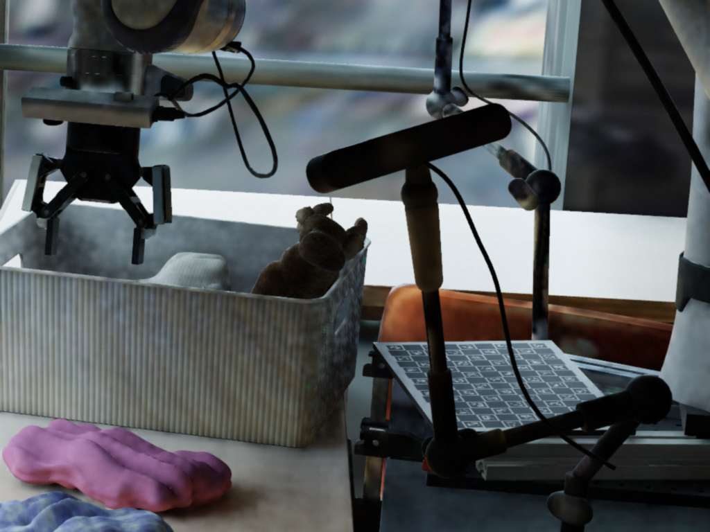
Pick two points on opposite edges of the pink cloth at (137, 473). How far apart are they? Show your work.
Actual size ≈ 21.5 cm
Edges: (11, 438), (220, 497)
Size in pixels = √((220 − 11)² + (497 − 438)²) = 217 px
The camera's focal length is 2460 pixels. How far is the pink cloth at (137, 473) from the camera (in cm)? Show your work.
Depth = focal length × actual size ÷ size in pixels = 2460 × 21.5 ÷ 217 = 243.7 cm
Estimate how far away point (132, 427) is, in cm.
253.5
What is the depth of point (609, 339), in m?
2.93
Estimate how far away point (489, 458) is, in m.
2.38
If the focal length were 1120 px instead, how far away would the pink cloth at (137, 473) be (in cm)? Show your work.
Depth = focal length × actual size ÷ size in pixels = 1120 × 21.5 ÷ 217 = 111.0 cm
